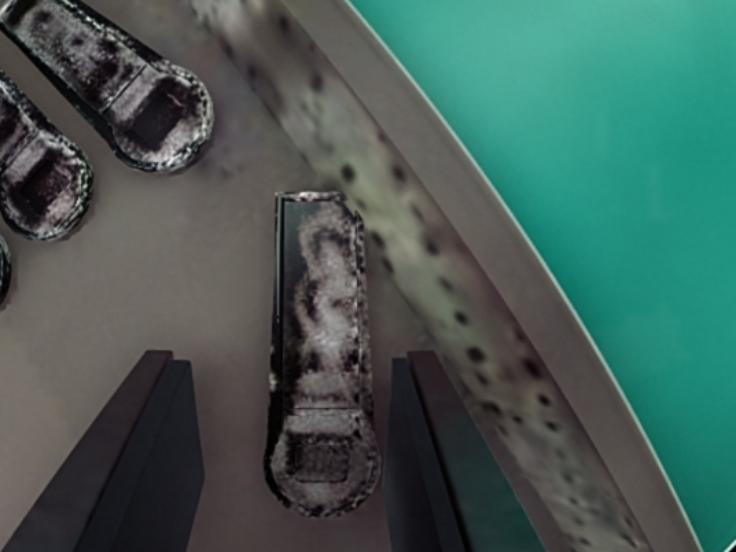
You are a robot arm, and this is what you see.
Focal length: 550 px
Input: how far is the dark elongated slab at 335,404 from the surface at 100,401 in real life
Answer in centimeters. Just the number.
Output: 4.2
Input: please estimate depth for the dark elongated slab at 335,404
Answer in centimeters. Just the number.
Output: 9.0
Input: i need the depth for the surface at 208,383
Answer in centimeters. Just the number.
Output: 9.0
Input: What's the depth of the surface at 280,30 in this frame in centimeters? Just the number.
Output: 7.7
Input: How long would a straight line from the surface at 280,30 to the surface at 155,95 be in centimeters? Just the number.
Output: 2.8
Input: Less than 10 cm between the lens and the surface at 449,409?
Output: Yep
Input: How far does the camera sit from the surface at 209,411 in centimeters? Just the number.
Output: 9.0
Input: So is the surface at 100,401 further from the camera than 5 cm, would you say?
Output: Yep
